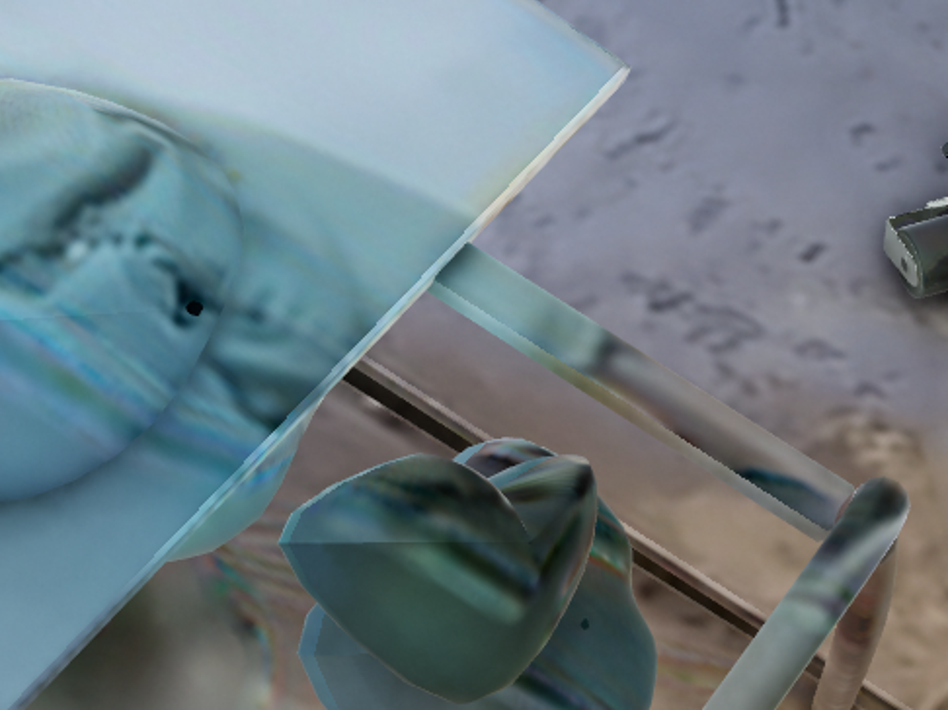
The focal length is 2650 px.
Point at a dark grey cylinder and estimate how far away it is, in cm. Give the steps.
Location: (919, 268)
Opposite edges: (915, 211), (915, 298)
Span in pixels = 298 - 211 = 87 px
Real span ~ 4.3 cm
Depth = focal length * real span / span in pixels = 2650 * 4.3 / 87 = 131.0 cm
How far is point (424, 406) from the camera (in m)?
1.257
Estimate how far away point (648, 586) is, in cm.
121.1
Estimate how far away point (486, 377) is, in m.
1.255
